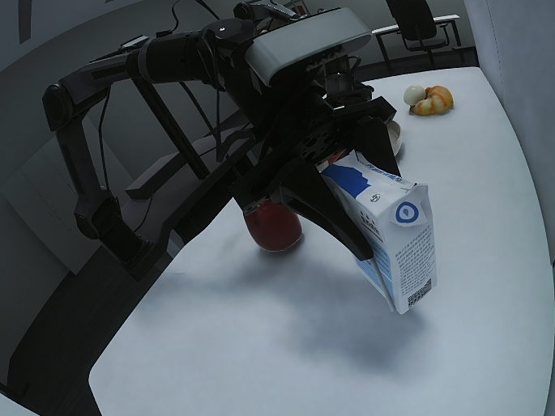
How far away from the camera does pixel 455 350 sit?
0.518ft

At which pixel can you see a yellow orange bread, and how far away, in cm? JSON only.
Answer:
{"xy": [436, 104], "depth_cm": 44.2}

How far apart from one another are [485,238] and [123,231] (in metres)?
0.626

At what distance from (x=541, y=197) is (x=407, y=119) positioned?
0.359 metres

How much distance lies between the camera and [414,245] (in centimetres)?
13.0

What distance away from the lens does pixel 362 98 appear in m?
0.434

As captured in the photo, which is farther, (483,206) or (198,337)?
(198,337)

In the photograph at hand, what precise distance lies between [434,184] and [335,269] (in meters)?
0.191

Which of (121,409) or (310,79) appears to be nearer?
(310,79)

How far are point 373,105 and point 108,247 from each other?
1.829 ft

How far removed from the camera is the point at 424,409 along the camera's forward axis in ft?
0.440

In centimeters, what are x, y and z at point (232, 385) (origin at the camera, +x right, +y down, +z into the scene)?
(-4.9, 19.2, 22.8)

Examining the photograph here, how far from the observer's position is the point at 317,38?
11.5 cm

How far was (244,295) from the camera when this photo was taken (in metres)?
0.329

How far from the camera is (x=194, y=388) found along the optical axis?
0.239 m

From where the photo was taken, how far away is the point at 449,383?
140 millimetres

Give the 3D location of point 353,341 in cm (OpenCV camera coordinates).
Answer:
(7.3, 12.8, 21.6)

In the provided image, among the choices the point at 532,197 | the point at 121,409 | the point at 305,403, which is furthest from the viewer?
the point at 121,409
